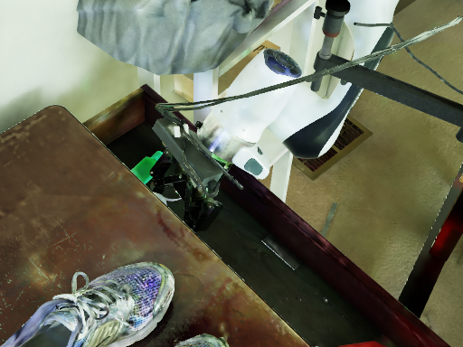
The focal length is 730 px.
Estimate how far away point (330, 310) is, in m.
1.186
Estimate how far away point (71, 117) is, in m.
1.229
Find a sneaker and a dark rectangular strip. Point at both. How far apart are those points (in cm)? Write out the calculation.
Sneaker: pixel (113, 319), depth ≈ 93.9 cm
Dark rectangular strip: pixel (278, 248), depth ≈ 124.5 cm
Difference in the image plane ≈ 24.2 cm
Depth difference = 124.5 - 93.9 = 30.6 cm
Total distance = √(difference in the image plane² + depth difference²) = √(24.2² + 30.6²) = 39.0 cm
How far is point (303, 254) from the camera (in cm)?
122.1
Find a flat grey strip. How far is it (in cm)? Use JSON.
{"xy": [335, 204], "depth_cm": 211.4}
